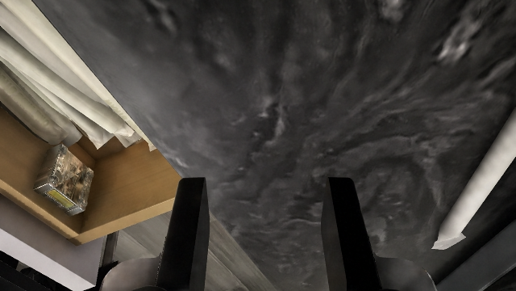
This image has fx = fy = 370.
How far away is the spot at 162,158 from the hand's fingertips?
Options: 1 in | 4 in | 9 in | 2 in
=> 9 in
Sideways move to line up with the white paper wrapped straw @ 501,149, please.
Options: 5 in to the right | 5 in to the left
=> 5 in to the right
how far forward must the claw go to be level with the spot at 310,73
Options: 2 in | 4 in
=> 2 in
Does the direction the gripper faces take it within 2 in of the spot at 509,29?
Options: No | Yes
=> No
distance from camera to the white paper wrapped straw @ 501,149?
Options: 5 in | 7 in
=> 7 in
